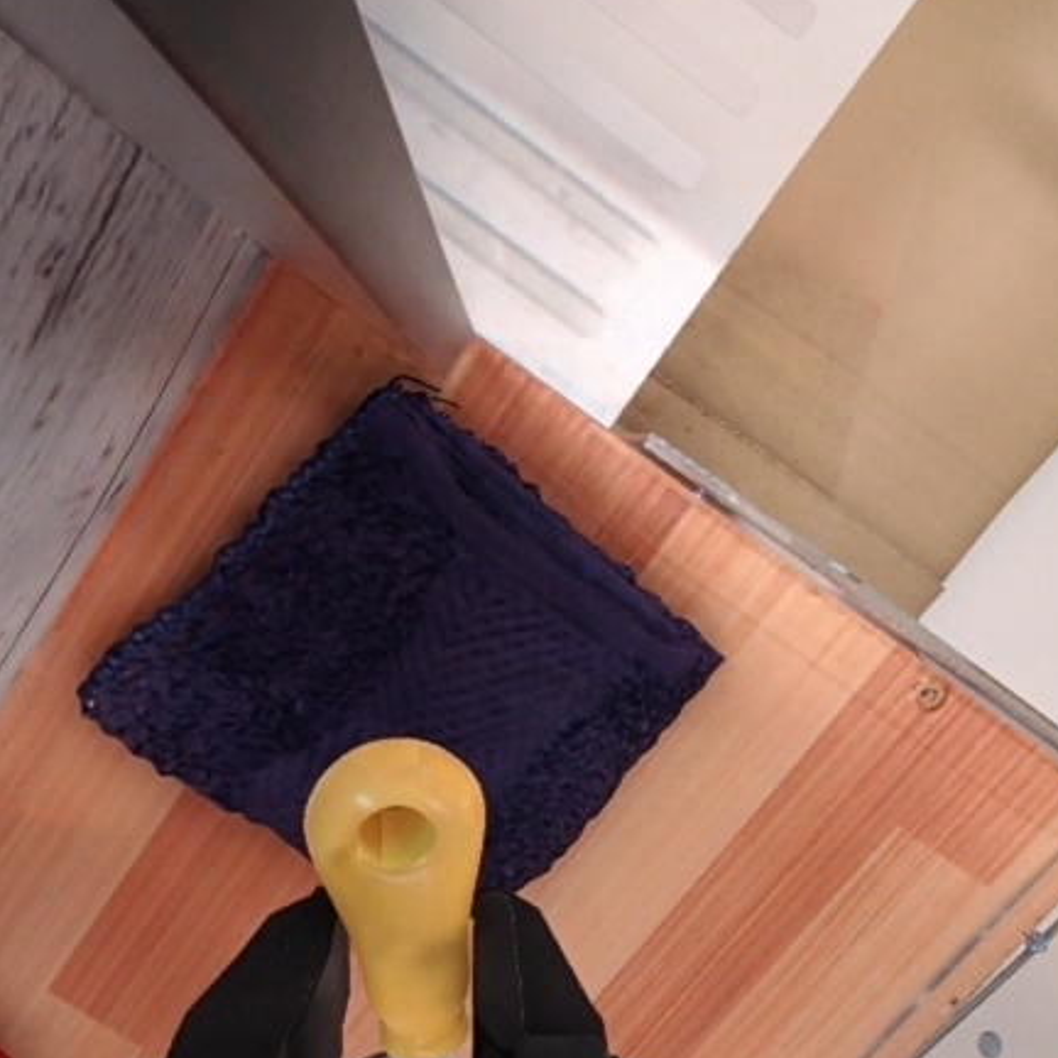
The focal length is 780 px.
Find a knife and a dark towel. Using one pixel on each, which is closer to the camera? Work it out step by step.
Knife: pixel (407, 919), depth ~ 11.8 cm
Dark towel: pixel (373, 532), depth ~ 16.5 cm
Depths: 11.8 < 16.5
Closer: knife
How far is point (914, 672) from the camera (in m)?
0.184
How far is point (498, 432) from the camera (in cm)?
17.6
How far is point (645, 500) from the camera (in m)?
0.178
